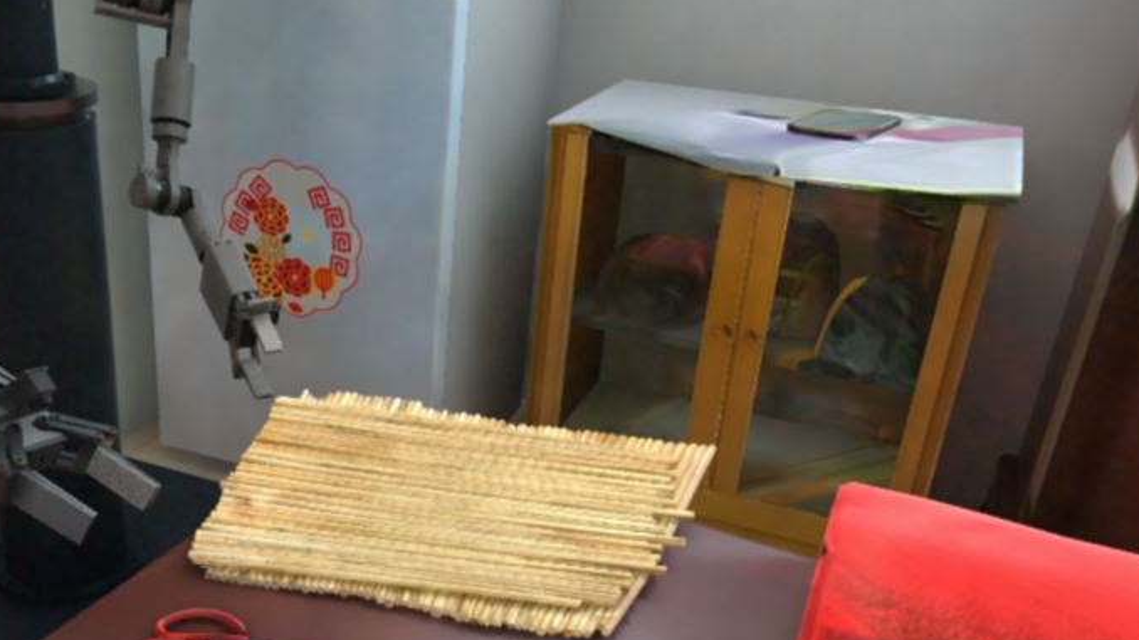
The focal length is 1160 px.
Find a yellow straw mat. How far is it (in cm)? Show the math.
Pixel: (452, 506)
Endpoints: (227, 480), (683, 548)
Size in the image = √((683 - 227)² + (548 - 480)²) = 461 px
Physical size ≈ 49.1 cm
Distance = focal length × physical size / size in the image = 1160 × 49.1 / 461 = 123.5 cm
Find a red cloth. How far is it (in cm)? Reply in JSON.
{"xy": [926, 629], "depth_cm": 91.2}
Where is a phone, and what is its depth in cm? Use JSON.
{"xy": [835, 126], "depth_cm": 180.3}
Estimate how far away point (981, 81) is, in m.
1.96
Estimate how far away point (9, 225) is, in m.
1.20
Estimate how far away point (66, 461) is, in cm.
86.2
